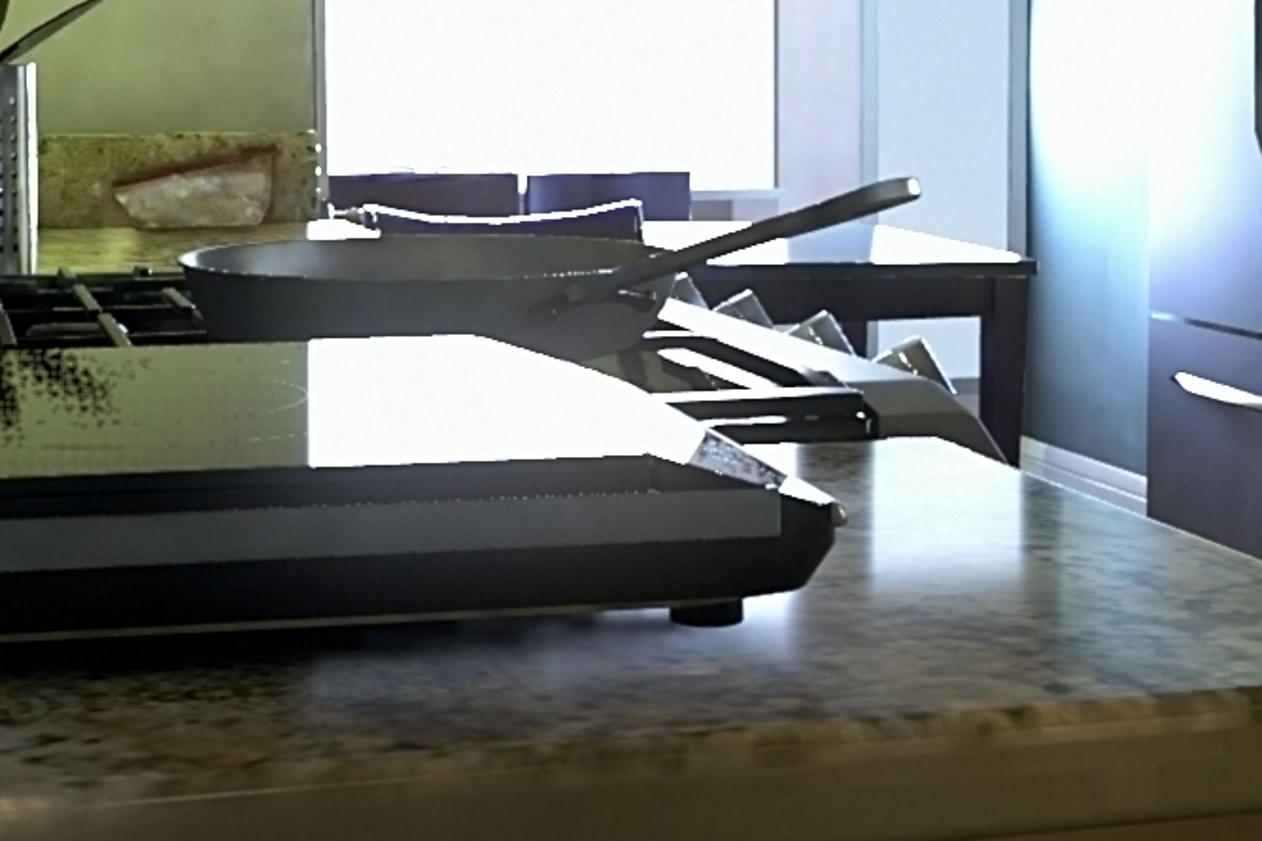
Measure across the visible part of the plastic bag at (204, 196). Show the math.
True span: about 16.4 cm
Opposite edges: (128, 213), (269, 182)
Span in the image = sqrt((269 - 128)^2 + (213 - 182)^2) = 144 px
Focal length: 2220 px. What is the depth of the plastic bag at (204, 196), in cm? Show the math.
Distance = focal length * true span / span in the image = 2220 * 16.4 / 144 = 252.8 cm
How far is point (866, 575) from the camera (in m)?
0.776
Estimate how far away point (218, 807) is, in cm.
55.9
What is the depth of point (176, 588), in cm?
64.3
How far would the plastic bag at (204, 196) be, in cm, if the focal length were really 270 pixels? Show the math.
Distance = focal length * true span / span in the image = 270 * 16.4 / 144 = 30.8 cm
